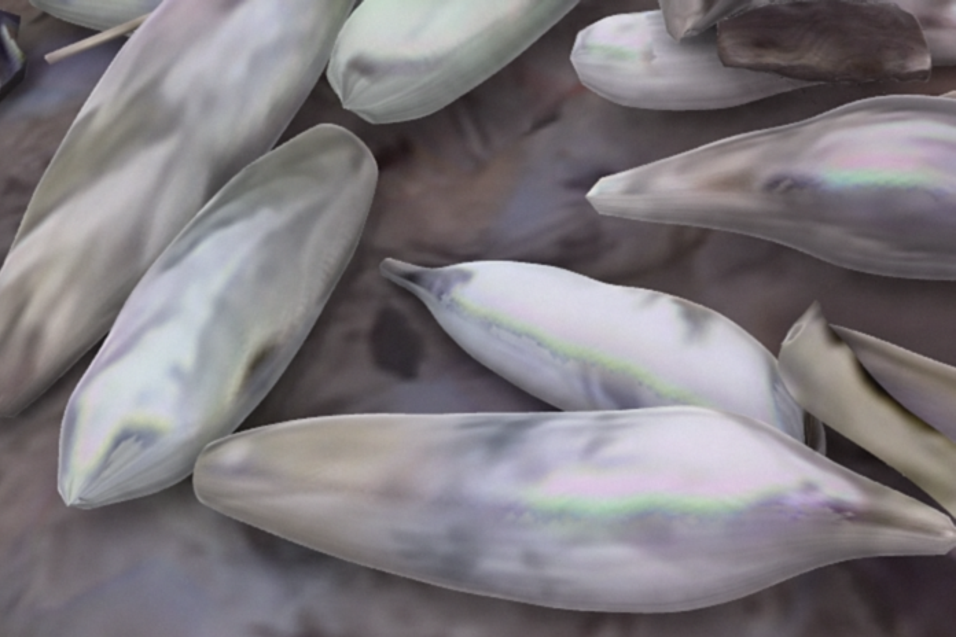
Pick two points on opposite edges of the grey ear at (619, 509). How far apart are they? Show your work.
True size ≈ 20.1 cm
Opposite edges: (240, 520), (920, 502)
Size in pixels = √((920 - 240)² + (520 - 502)²) = 680 px
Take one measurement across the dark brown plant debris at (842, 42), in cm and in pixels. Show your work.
True size ≈ 7.4 cm
Opposite edges: (717, 42), (927, 42)
Size in pixels = 927 - 717 = 210 px
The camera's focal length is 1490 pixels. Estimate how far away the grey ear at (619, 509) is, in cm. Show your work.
Distance from the camera = focal length · true size / size in pixels = 1490 · 20.1 / 680 = 44.0 cm
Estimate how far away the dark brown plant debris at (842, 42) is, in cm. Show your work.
Distance from the camera = focal length · true size / size in pixels = 1490 · 7.4 / 210 = 52.5 cm
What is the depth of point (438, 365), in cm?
51.7
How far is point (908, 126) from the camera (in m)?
0.463
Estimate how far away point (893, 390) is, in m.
0.436
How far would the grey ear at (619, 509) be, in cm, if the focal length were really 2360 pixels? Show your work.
Distance from the camera = focal length · true size / size in pixels = 2360 · 20.1 / 680 = 69.8 cm
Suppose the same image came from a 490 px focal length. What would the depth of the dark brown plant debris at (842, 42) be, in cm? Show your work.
Distance from the camera = focal length · true size / size in pixels = 490 · 7.4 / 210 = 17.3 cm
